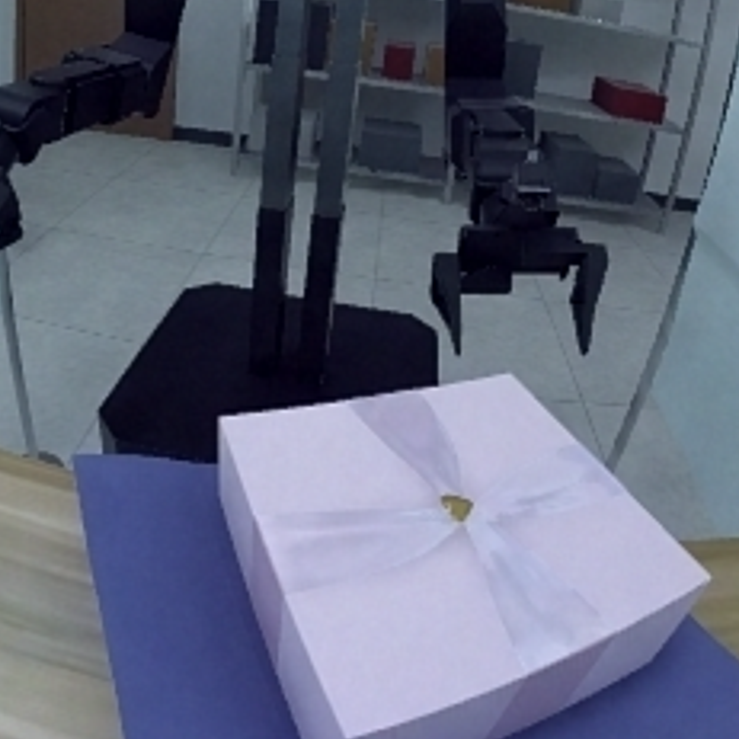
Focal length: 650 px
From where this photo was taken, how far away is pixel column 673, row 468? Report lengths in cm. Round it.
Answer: It's 153 cm away.
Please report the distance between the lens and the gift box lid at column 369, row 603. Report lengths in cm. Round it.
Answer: The depth is 22 cm.
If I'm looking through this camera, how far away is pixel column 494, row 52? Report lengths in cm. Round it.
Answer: About 80 cm from the camera.
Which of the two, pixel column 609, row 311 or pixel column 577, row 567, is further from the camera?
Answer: I think pixel column 609, row 311.
